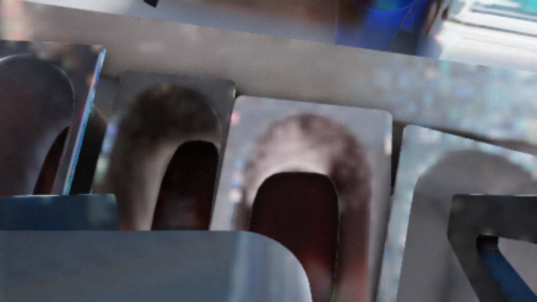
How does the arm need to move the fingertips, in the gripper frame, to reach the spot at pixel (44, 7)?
Left: 7.2 inches, then up: 3.2 inches, then forward: 8.1 inches

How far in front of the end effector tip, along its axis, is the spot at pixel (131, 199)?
6.2 inches

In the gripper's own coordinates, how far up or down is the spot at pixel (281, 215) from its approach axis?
Down: 3.0 inches

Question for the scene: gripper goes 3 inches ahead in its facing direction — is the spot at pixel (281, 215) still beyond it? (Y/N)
Y

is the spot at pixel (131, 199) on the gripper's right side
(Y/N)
N

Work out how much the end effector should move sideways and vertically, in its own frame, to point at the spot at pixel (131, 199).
Left: 4.3 inches, then down: 2.4 inches

